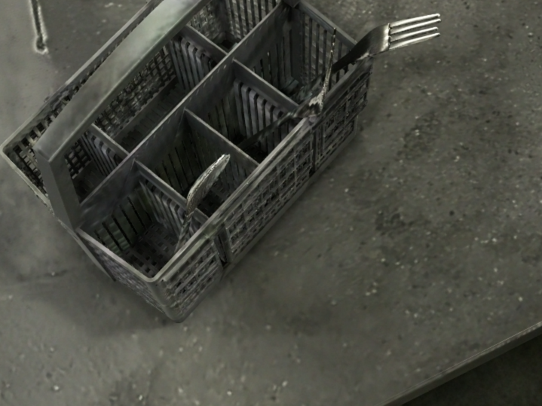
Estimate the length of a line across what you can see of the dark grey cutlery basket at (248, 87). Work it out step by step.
True size ≈ 23.8 cm
Opposite edges: (79, 246), (309, 4)
Apparent size = √((309 - 79)² + (246 - 4)²) = 334 px
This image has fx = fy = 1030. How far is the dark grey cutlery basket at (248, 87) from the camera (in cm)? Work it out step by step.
Distance = focal length · true size / apparent size = 1030 · 23.8 / 334 = 73.4 cm
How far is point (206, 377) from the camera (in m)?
0.741
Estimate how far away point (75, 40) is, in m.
0.865
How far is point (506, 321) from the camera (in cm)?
73.4
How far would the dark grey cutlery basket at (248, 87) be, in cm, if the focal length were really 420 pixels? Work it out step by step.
Distance = focal length · true size / apparent size = 420 · 23.8 / 334 = 29.9 cm
